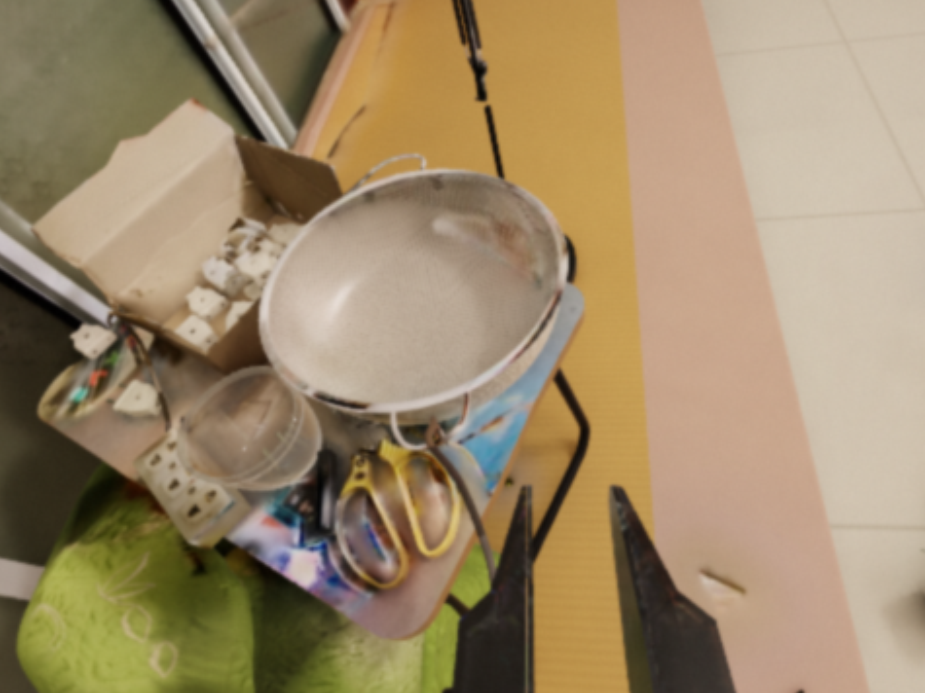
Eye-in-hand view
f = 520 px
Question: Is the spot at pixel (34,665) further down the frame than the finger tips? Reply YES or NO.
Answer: YES.

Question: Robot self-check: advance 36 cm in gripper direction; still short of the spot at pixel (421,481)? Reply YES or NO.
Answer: NO.

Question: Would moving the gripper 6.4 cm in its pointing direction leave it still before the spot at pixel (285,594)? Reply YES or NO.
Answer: YES.

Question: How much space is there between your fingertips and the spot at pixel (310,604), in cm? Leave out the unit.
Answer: 41.7

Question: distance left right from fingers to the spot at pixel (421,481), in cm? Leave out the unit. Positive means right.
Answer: -10.4

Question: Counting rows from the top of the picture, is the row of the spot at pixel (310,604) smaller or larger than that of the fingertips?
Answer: Larger.

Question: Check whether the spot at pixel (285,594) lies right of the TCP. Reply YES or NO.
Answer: NO.

